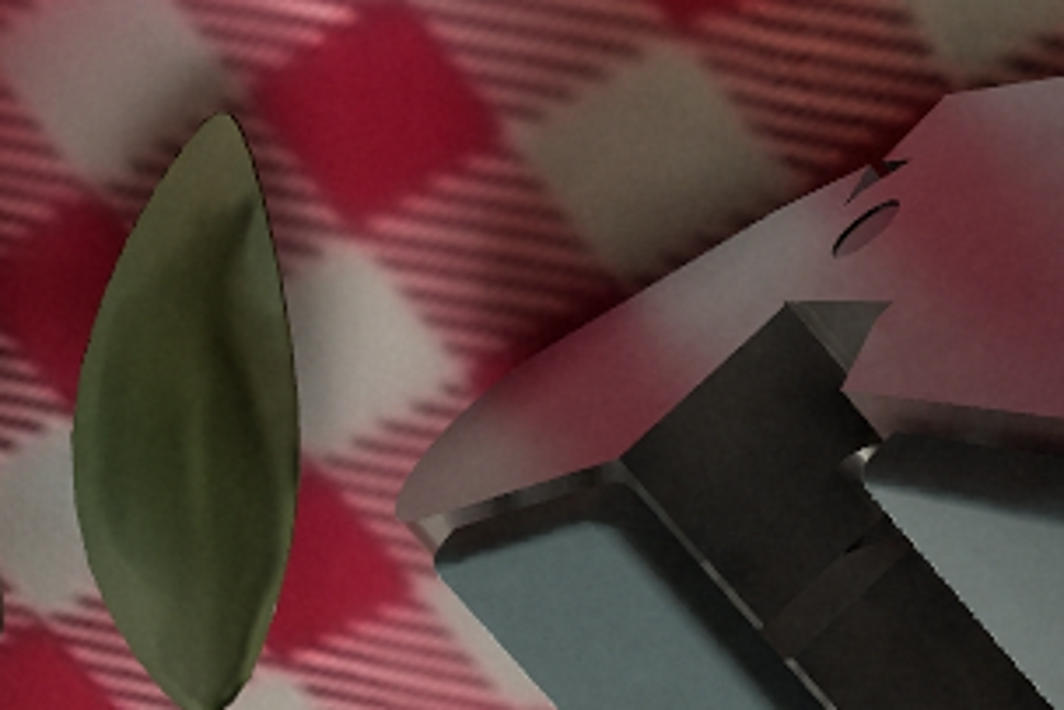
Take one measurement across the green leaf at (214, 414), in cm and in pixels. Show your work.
Actual span ≈ 1.3 cm
Edges: (73, 414), (301, 414)
Span in pixels = 301 - 73 = 228 px
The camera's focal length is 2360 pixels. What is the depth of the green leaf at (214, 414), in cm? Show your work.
Distance = focal length · actual span / span in pixels = 2360 · 1.3 / 228 = 13.5 cm
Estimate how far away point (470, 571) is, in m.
0.120
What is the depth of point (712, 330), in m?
0.117
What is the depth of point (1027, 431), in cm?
8.3
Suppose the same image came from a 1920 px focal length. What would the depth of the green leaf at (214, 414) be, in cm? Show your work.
Distance = focal length · actual span / span in pixels = 1920 · 1.3 / 228 = 10.9 cm
